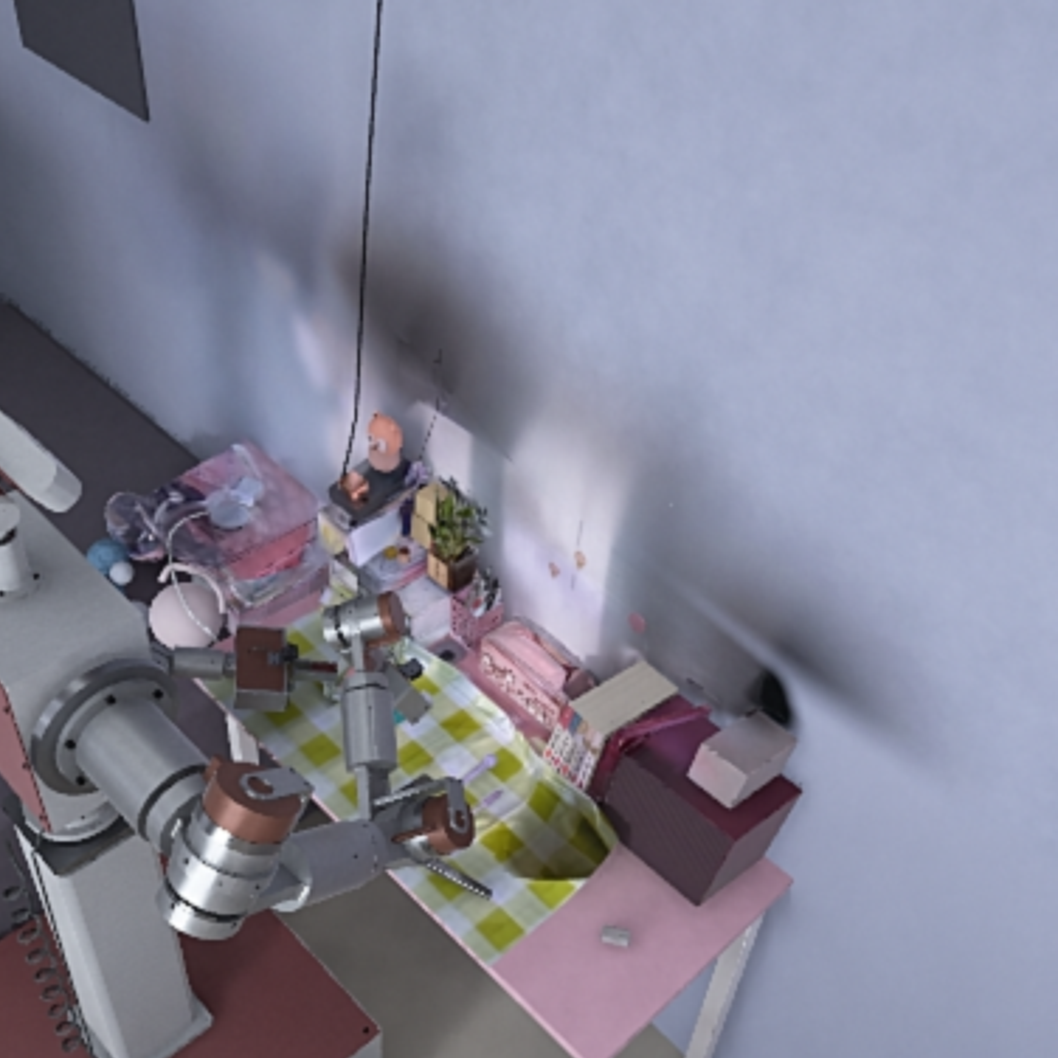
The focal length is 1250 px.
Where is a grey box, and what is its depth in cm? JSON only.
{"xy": [749, 747], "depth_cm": 173.9}
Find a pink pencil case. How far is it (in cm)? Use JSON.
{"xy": [527, 673], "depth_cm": 208.3}
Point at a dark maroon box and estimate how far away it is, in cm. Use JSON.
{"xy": [657, 817], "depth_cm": 184.0}
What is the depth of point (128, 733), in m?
1.317
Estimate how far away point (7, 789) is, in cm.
212.4
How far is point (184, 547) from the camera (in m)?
2.365
